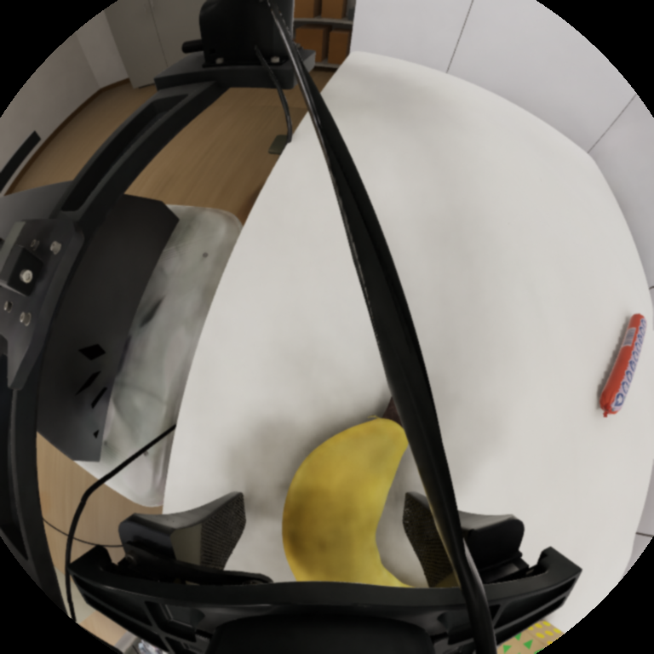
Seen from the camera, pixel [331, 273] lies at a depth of 0.169 metres.
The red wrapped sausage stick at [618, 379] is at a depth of 0.138 metres.
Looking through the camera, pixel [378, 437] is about 0.115 metres away.
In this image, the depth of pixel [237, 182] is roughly 1.121 metres.
